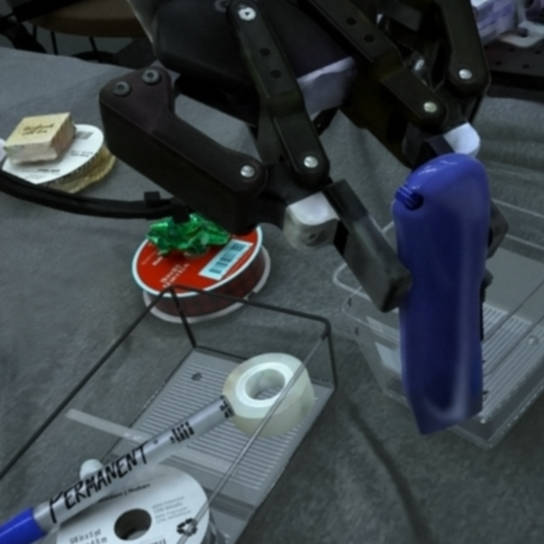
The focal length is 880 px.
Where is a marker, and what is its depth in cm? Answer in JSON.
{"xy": [71, 500], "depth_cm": 46.6}
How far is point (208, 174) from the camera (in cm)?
25.9
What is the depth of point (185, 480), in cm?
48.5
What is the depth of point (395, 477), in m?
0.490
